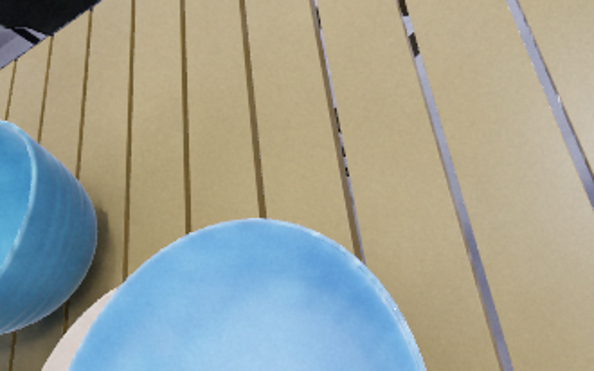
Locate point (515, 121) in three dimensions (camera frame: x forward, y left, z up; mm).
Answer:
(203, -102, 30)

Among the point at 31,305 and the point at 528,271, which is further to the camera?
the point at 31,305

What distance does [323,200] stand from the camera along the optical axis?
25.2cm

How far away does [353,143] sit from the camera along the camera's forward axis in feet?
0.838

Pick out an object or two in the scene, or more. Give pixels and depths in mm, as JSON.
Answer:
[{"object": "blue bowl", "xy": [8, 242], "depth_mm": 388}]

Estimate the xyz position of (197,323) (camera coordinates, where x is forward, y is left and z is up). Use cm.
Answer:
(17.9, 3.5, -5.2)

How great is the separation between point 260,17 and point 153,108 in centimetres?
10.4

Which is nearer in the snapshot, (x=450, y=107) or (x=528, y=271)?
(x=528, y=271)

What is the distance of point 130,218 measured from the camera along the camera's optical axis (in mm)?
344

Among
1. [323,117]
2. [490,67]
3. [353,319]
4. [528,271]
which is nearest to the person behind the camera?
[353,319]

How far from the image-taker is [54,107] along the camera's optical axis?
1.541 ft

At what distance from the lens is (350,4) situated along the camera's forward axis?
0.302 meters

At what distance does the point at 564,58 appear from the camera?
0.201 meters

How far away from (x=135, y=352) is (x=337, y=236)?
0.105 m

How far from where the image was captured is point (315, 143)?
0.272 m

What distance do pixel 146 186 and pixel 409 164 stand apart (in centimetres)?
19.6

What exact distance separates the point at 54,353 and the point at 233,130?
0.165 metres

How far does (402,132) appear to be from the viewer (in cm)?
23.9
